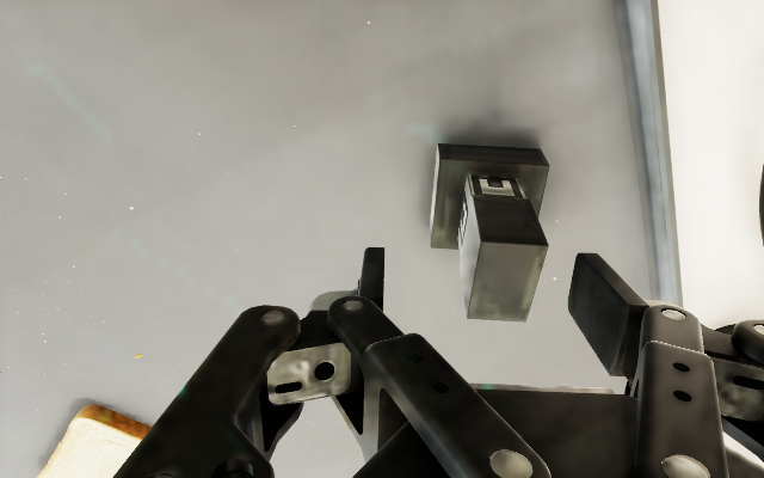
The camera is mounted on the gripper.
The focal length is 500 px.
After going 60 mm forward, am I still short of the spot at column 543, row 51? Write 1 for yes and 0 for no. 0
With 20 mm more along my pointing direction, would I still be short of the spot at column 339, row 181? Write 1 for yes and 0 for no. 1
How much more forward travel do the fingers need to be level with the spot at column 172, row 308? (in mm) Reply in plain English. 66 mm from the fingertips.
Would you need to slide right to line up with the spot at column 172, row 308? Write 1 for yes and 0 for no. 0
